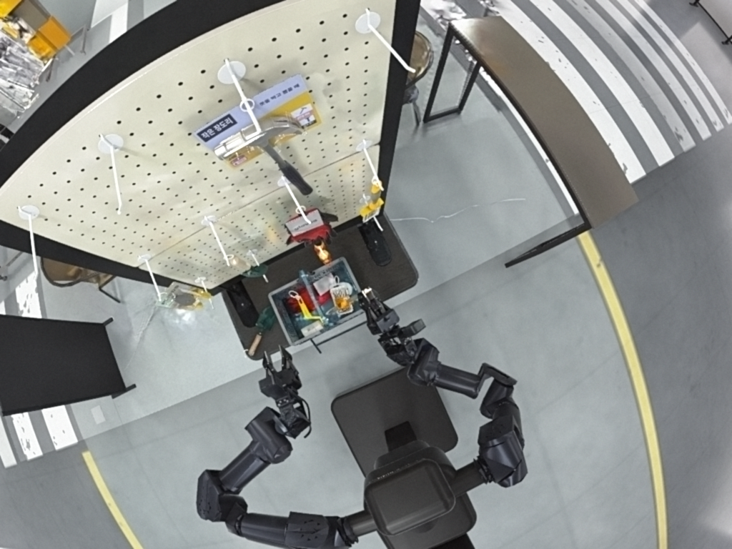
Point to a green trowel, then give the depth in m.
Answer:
(266,317), 1.257 m

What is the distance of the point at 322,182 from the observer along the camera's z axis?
2.355ft

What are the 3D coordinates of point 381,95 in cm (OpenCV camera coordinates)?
(2.6, -29.8, 50.1)

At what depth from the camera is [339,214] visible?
965mm

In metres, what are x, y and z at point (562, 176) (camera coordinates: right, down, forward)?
(0.823, -0.409, 1.191)

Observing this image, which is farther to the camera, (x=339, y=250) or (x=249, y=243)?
(x=339, y=250)

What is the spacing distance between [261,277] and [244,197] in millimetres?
722

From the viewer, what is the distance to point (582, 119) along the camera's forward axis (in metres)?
1.208

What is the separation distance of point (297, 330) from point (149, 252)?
0.734m

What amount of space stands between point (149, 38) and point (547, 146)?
1396 millimetres

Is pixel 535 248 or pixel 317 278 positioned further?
pixel 535 248

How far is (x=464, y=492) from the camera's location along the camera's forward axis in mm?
608

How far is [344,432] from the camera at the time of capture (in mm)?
1674

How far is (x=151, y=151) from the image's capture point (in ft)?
1.180

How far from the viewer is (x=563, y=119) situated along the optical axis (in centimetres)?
120.2

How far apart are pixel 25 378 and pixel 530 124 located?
2.772 metres

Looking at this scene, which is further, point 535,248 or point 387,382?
point 535,248

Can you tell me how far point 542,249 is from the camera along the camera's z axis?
1.561m
